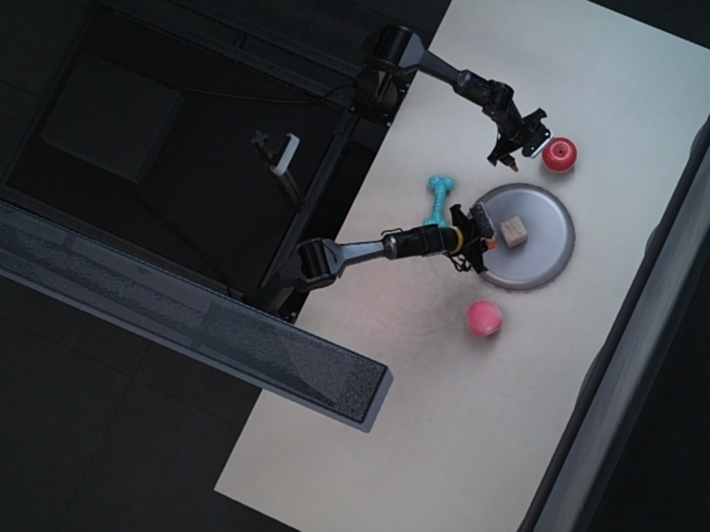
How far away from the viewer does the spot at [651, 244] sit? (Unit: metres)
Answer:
approx. 3.32 m
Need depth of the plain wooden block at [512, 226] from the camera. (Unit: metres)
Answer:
approx. 4.54 m
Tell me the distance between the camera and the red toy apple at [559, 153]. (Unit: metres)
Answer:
approx. 4.57 m
